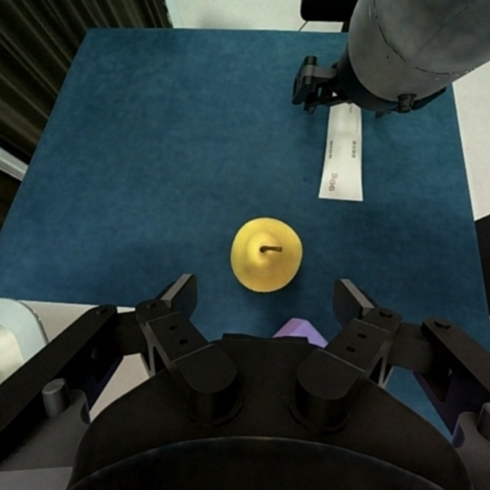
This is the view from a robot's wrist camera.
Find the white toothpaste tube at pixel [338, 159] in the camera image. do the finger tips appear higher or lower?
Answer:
lower
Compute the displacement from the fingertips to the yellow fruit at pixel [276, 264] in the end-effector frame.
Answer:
1.0 cm right, then 0.1 cm up, then 4.3 cm forward
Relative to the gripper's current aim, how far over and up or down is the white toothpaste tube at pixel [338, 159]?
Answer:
9.5 cm right, then 9.8 cm up
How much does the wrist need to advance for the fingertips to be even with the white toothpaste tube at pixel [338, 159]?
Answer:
18.7 cm
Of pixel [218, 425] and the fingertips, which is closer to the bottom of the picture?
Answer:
pixel [218, 425]
